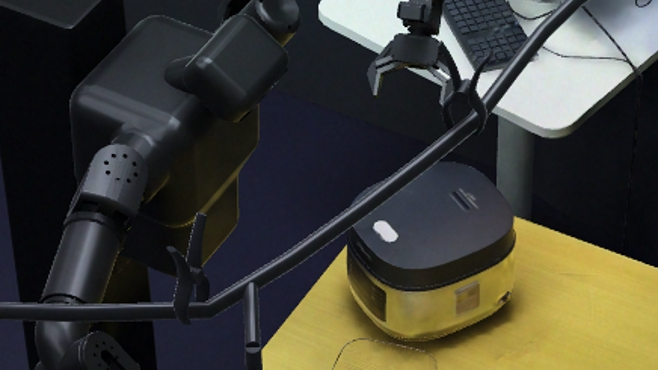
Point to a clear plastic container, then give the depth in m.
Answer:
(421, 366), 4.428 m

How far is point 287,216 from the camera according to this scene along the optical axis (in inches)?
232.16

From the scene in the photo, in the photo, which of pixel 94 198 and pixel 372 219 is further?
pixel 372 219

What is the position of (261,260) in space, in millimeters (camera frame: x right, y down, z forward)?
(-144, 162, 5797)

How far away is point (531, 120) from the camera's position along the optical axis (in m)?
4.974

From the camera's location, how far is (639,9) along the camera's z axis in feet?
17.081

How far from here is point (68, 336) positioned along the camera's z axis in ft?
12.449

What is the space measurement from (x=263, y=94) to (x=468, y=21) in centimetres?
123.4

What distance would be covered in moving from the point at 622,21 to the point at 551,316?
795 millimetres

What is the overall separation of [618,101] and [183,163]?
176.8 cm

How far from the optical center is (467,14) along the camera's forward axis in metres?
5.176

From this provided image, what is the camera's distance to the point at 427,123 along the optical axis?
6011mm

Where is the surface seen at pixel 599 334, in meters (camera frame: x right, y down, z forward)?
(0.459, 0.253, 4.588)

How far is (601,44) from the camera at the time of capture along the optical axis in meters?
5.131

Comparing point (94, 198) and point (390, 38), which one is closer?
point (94, 198)

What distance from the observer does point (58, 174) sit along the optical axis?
427.9 centimetres

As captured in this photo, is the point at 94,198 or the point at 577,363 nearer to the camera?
the point at 94,198

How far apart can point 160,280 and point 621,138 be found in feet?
3.348
